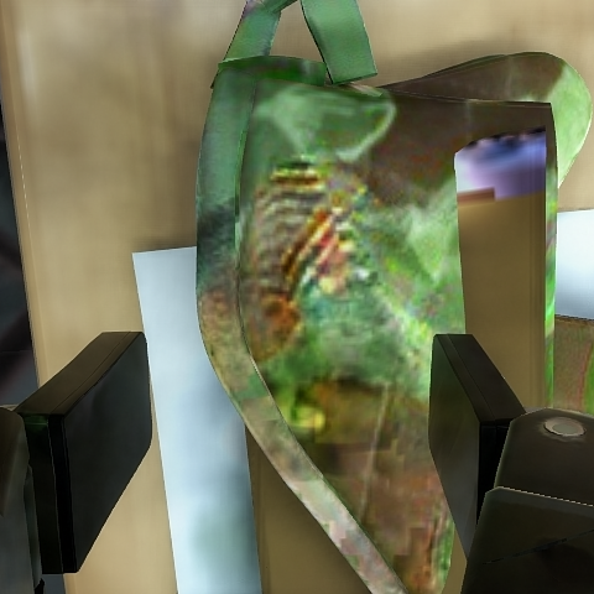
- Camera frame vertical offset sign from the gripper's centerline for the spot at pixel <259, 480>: Down
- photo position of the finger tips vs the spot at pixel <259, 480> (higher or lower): Higher
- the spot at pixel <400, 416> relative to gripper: 0.02m right, 0.02m down and 0.02m forward
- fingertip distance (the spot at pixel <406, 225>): 0.04m
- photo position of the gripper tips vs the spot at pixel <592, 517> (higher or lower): Higher
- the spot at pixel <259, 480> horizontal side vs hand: Left
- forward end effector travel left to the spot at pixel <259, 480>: 0.04m
